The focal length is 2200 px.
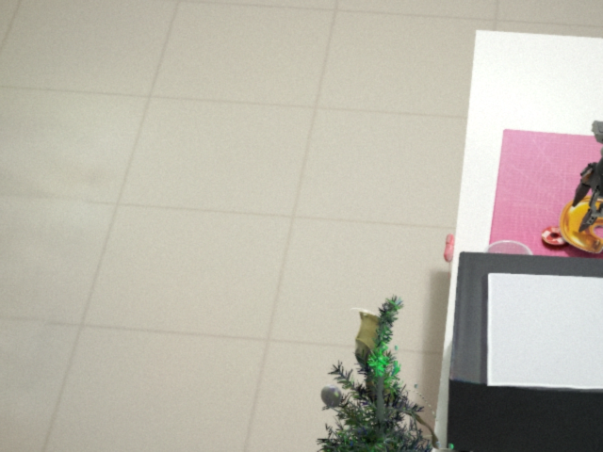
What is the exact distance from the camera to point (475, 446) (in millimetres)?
4030

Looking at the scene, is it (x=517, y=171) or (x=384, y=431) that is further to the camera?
(x=517, y=171)

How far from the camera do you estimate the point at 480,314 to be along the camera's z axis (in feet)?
13.303

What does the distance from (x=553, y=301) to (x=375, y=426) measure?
0.677 meters

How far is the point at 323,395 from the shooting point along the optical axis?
11.761ft

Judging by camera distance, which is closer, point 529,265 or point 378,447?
point 378,447

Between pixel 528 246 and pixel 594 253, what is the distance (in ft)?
0.439

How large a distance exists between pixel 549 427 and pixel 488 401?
0.409 feet

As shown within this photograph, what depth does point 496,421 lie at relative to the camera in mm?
3975

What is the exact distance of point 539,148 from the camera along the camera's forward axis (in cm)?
470.9

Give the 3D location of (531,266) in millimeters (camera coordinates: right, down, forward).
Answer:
(435, 77, 4152)

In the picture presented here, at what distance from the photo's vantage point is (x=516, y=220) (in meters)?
4.530

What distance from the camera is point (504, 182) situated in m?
4.625

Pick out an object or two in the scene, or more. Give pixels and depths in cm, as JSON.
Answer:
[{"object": "red white disc", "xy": [558, 243], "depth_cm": 445.4}]

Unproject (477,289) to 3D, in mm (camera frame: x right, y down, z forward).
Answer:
(329, 119, 4107)

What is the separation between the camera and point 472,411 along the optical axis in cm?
396.7

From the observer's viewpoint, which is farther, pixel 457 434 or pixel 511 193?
pixel 511 193

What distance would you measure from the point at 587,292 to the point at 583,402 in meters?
0.263
